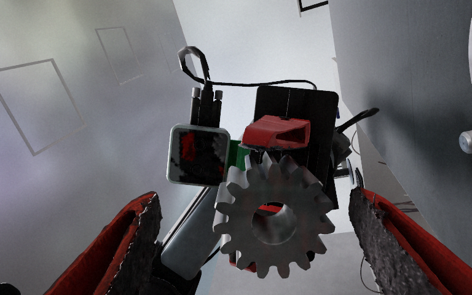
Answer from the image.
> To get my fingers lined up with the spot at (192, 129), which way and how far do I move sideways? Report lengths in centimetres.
That's 3.5 centimetres left.
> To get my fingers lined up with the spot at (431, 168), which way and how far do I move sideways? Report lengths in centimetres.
That's 21.9 centimetres right.
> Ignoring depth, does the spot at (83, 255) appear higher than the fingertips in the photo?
No.
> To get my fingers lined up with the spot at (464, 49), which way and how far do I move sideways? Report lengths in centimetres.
That's 17.1 centimetres right.
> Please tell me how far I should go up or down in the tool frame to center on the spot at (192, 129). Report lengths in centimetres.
Move 1.6 centimetres down.
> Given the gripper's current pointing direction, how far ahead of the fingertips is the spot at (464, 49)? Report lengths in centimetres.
Estimated 15.3 centimetres.
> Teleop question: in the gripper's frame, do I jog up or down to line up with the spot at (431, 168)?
Move down.
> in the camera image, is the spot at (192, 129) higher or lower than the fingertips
The spot at (192, 129) is higher in the camera image.
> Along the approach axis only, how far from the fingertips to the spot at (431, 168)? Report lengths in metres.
Something like 0.200 metres.
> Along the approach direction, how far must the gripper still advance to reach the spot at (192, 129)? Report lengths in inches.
It's 4.2 inches.
